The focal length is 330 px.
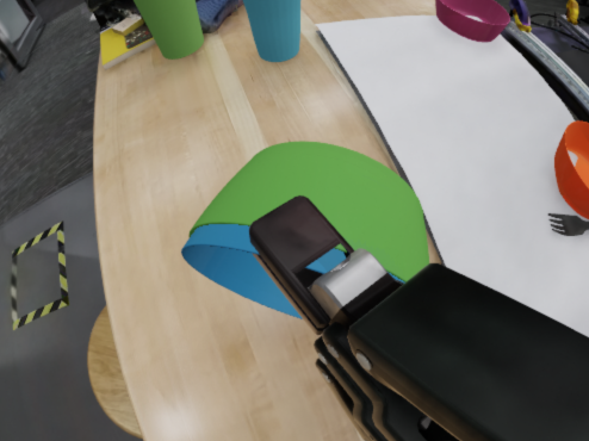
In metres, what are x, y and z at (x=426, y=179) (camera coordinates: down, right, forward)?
(-0.040, 0.120, 0.289)

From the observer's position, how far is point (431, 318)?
5.7 centimetres

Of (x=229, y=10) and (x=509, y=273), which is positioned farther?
(x=229, y=10)

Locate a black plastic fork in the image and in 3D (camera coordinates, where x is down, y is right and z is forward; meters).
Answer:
(577, 225), at (-0.004, 0.303, 0.267)

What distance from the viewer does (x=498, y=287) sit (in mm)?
246

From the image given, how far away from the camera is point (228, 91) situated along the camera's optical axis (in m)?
0.378

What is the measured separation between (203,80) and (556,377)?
0.440 m

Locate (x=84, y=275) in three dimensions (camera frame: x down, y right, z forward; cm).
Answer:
(24.2, -104.5, 140.6)

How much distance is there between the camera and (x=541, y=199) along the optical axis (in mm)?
277

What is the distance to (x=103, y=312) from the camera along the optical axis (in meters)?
0.629

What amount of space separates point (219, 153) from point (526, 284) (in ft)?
1.066

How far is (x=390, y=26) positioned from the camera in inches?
15.95

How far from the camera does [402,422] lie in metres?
0.066

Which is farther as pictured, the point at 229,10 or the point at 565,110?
the point at 229,10

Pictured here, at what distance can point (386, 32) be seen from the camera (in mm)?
400

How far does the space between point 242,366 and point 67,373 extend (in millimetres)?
1519

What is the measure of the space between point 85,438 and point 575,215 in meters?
1.772

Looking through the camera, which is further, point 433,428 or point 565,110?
point 565,110
